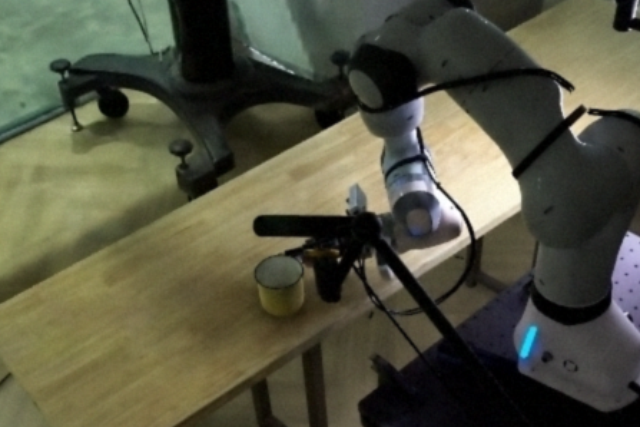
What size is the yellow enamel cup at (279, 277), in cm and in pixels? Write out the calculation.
Actual size ≈ 12.4 cm
Endpoints: (279, 252), (279, 315)
Apparent size = 315 − 252 = 63 px
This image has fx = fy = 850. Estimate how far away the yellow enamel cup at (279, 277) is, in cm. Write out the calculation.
Depth = focal length × actual size / apparent size = 850 × 12.4 / 63 = 167.3 cm
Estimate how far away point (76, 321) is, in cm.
172.0
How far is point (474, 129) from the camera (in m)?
2.057
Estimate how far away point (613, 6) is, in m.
2.404
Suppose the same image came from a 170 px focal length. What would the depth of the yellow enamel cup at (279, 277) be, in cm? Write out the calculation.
Depth = focal length × actual size / apparent size = 170 × 12.4 / 63 = 33.5 cm
